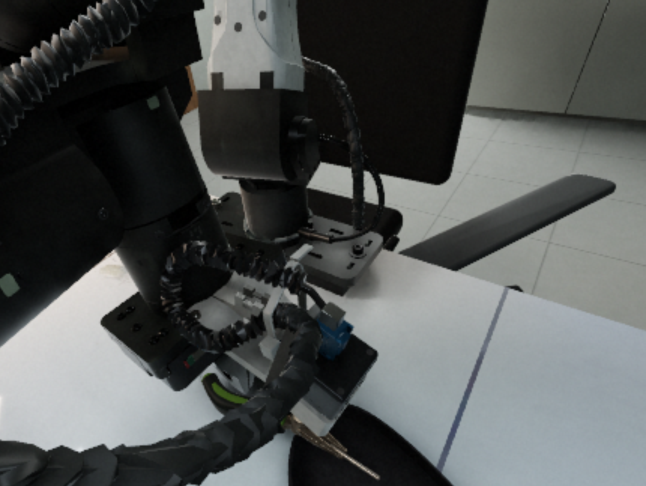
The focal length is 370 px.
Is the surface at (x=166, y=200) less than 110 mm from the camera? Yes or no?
No.
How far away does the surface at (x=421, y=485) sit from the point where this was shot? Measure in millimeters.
215 mm.
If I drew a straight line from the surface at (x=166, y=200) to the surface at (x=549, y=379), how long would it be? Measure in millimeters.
274 mm.
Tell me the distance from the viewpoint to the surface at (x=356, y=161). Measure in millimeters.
278 mm.
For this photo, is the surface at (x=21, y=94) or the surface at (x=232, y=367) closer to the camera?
The surface at (x=21, y=94).
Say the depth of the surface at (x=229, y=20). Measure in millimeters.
249 mm.
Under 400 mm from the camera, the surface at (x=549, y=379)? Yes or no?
Yes.
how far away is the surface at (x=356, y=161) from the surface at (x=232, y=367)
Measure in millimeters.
168 mm.
